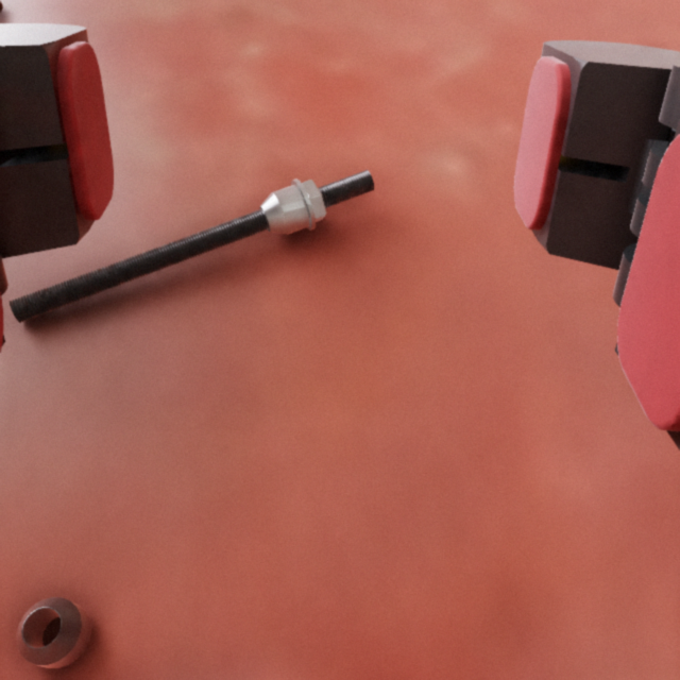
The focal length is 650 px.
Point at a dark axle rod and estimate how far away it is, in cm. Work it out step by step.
Position in the image: (307, 210)
Edges: (9, 302), (372, 181)
Size in the image = √((372 − 9)² + (302 − 181)²) = 383 px
Actual size ≈ 13.8 cm
Depth = focal length × actual size / size in the image = 650 × 13.8 / 383 = 23.4 cm
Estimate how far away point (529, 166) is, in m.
0.15
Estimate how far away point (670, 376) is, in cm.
7.7
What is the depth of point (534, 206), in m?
0.14
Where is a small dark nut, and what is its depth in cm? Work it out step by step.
Position in the image: (27, 642)
Edges: (22, 618), (84, 649)
Size in the image = √((84 − 22)² + (649 − 618)²) = 69 px
Actual size ≈ 1.8 cm
Depth = focal length × actual size / size in the image = 650 × 1.8 / 69 = 17.0 cm
